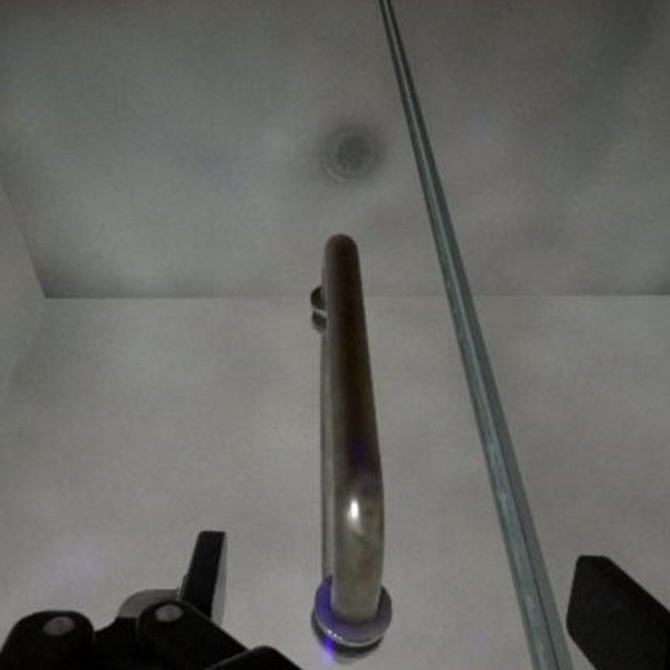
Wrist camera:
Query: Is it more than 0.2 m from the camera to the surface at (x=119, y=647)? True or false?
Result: false
